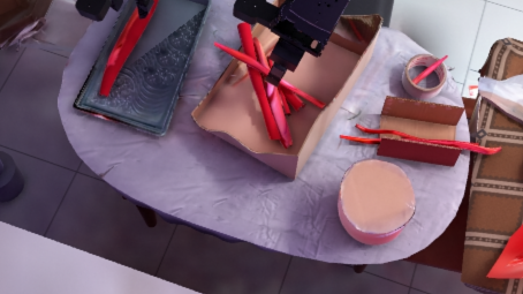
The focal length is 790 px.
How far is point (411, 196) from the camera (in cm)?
140.0
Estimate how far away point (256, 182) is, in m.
1.519
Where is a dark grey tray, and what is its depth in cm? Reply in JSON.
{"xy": [139, 104], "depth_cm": 157.9}
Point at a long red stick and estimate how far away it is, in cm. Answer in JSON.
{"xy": [248, 60], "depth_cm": 157.2}
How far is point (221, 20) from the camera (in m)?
1.692
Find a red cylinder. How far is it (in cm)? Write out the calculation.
Position in the image: (372, 191)
Endpoints: (368, 244), (385, 161)
Apparent size = √((385 - 368)² + (244 - 161)²) = 85 px
Real size ≈ 15.5 cm
Distance from the camera = focal length · real size / apparent size = 790 · 15.5 / 85 = 144.1 cm
